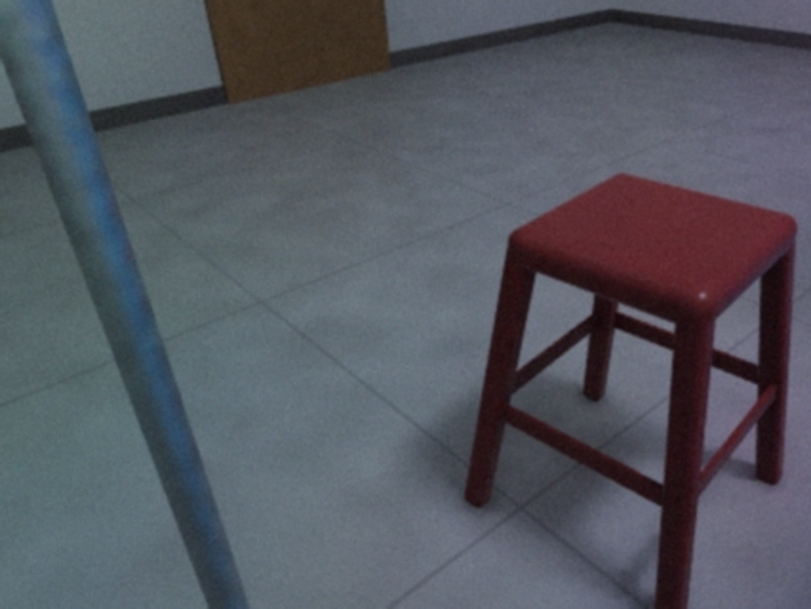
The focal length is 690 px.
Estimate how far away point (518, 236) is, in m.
0.833
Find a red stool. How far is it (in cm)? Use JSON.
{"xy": [716, 261], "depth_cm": 75.7}
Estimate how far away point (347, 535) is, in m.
1.023
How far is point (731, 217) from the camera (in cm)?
85.3
